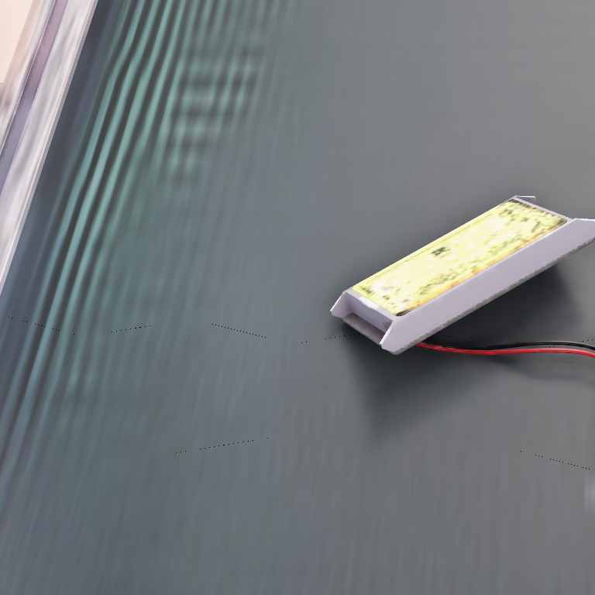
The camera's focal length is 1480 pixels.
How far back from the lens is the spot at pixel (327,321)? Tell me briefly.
About 708 mm from the camera.
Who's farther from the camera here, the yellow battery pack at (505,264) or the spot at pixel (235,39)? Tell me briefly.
Farther: the spot at pixel (235,39)
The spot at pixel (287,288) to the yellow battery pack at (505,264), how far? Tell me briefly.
I get 115 mm.
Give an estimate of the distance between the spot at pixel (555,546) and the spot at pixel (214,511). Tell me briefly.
Straight line: 148 mm.
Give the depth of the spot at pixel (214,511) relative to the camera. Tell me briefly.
651 mm.
